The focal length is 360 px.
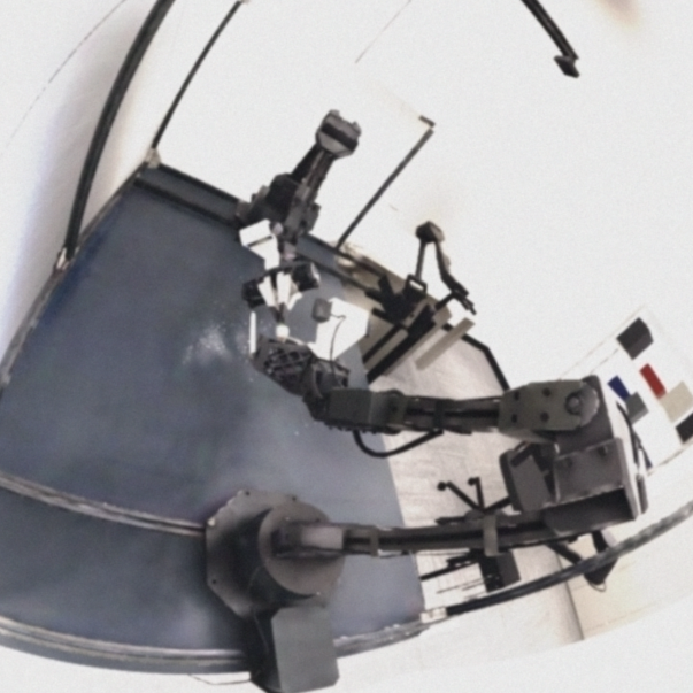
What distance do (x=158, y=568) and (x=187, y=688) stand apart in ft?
2.719

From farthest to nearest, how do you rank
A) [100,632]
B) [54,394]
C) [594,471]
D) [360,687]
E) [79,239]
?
[360,687], [79,239], [54,394], [100,632], [594,471]

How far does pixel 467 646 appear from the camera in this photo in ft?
4.252

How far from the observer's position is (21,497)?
11.03 inches

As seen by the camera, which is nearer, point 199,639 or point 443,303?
point 199,639

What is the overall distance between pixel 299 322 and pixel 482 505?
1.765 meters

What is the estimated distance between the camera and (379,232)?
190.5 centimetres

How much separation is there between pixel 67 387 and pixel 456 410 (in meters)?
0.519

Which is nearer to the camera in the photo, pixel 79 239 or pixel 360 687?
pixel 79 239

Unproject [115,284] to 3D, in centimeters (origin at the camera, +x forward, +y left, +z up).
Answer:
(58.8, 44.8, 11.9)

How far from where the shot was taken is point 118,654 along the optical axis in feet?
0.762

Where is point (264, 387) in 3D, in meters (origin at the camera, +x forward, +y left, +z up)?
(0.683, 0.159, -0.081)

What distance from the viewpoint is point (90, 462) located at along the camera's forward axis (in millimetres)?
379

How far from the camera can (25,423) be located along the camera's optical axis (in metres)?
0.339

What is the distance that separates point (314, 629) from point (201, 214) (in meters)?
1.013

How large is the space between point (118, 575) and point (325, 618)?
26.3 centimetres

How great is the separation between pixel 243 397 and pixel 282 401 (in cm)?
8.5

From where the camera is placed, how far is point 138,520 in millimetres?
367

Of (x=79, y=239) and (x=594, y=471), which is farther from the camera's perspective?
(x=79, y=239)

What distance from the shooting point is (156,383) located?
1.741 feet

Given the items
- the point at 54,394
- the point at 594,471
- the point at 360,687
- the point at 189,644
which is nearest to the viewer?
the point at 594,471

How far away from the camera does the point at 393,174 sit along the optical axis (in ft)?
3.672

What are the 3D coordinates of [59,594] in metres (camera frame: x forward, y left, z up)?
(0.245, 0.327, -0.289)
